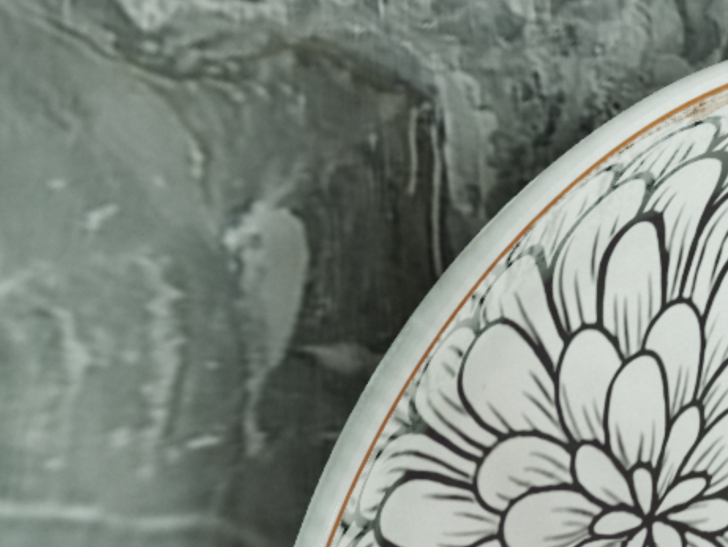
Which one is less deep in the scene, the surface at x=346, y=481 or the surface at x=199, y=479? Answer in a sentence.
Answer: Between the surface at x=346, y=481 and the surface at x=199, y=479, the one that comes first in depth is the surface at x=346, y=481.
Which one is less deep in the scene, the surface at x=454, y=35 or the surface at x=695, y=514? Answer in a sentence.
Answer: Between the surface at x=454, y=35 and the surface at x=695, y=514, the one that comes first in depth is the surface at x=454, y=35.
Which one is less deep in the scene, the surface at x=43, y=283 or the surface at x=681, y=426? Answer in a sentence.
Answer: Between the surface at x=43, y=283 and the surface at x=681, y=426, the one that comes first in depth is the surface at x=43, y=283.
